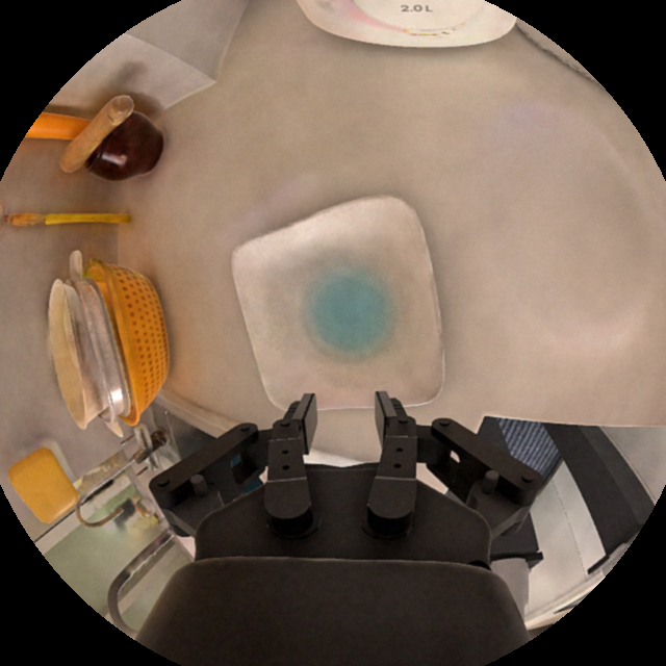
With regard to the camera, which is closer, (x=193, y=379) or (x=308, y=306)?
(x=308, y=306)

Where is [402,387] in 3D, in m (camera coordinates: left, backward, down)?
(-0.056, -0.197, 0.045)

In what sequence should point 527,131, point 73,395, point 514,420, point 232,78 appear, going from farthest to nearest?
point 514,420 > point 73,395 > point 232,78 > point 527,131

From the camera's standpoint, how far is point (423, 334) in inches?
7.28

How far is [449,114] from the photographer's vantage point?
14.4 centimetres

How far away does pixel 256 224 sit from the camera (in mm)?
225

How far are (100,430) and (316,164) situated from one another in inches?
21.97

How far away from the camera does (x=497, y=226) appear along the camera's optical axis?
0.16 m

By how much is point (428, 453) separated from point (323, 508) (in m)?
0.06

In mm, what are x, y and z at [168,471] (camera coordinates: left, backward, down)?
(60, -68, 51)

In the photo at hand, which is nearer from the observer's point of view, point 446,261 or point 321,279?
point 446,261

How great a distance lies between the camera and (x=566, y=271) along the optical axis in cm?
14.8

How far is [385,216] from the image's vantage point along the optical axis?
0.17 meters

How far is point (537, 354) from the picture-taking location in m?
0.18

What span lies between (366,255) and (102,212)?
44.5 centimetres

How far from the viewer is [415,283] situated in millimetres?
178

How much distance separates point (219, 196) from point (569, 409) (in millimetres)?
443
